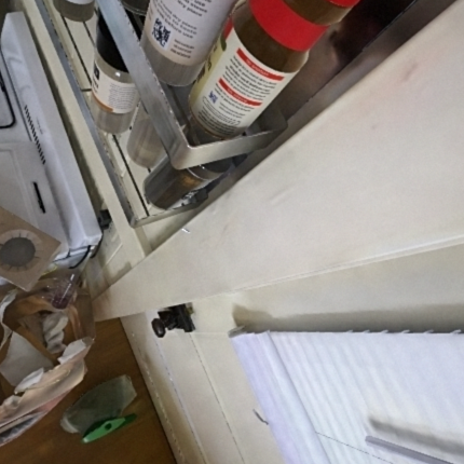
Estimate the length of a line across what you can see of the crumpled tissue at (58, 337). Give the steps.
Real span: about 10.3 cm
Edge pixels: (53, 313), (61, 351)
Span in the image = sqrt((61 - 53)^2 + (351 - 313)^2) = 39 px
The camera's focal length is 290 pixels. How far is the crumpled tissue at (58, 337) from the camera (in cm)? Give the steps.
Distance = focal length * real span / span in the image = 290 * 10.3 / 39 = 76.6 cm
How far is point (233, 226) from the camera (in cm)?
26.0
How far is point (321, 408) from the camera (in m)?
0.414
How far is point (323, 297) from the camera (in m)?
0.373
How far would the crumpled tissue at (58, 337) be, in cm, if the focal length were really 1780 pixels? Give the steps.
Distance = focal length * real span / span in the image = 1780 * 10.3 / 39 = 470.1 cm
